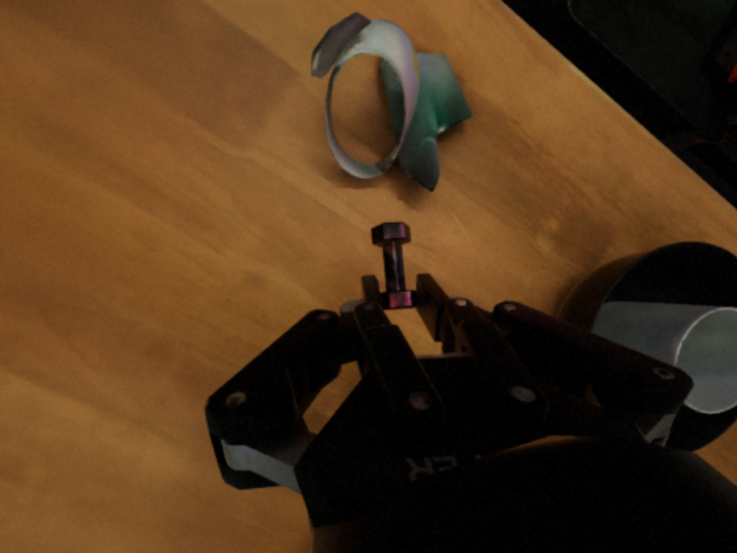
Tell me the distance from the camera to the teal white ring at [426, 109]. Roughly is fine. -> 23 cm
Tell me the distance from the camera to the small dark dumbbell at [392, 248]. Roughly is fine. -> 17 cm
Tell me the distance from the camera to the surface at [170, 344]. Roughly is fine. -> 23 cm
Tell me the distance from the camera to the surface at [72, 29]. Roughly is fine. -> 20 cm
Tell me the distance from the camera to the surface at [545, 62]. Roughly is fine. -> 27 cm
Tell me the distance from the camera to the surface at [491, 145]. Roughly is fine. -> 27 cm
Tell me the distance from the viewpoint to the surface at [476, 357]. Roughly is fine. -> 9 cm
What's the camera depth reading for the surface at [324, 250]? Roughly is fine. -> 25 cm
